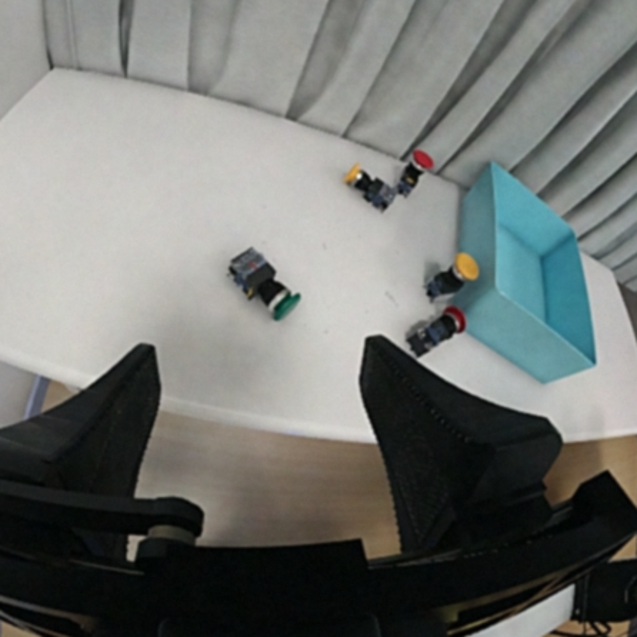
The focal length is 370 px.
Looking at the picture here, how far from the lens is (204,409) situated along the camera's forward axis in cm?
32.0

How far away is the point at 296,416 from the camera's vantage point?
13.83 inches

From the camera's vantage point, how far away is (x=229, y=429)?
1027 mm

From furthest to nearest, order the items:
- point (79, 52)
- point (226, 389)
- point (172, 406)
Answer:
point (79, 52) → point (226, 389) → point (172, 406)

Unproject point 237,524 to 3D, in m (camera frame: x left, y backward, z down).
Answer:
(0.203, -0.918, 0.583)

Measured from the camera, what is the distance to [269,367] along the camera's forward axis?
36.1 cm

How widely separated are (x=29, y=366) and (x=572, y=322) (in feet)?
2.401

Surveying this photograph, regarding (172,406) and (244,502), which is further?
(244,502)

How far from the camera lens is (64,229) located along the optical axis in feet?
1.067

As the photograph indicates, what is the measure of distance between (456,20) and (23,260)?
0.593 meters

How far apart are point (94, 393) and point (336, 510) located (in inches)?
44.39

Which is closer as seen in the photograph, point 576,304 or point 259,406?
point 259,406

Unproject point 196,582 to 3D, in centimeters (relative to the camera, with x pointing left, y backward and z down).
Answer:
(1.0, -2.6, 2.4)

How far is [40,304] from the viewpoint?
0.286 meters

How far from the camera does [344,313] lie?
0.426 meters

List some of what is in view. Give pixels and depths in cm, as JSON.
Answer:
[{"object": "blue box", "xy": [536, 334], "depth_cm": 43.8}, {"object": "yellow button", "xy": [440, 282], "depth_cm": 46.6}, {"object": "red button", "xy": [449, 317], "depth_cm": 44.1}]

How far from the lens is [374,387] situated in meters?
0.114

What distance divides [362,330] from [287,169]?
252 millimetres
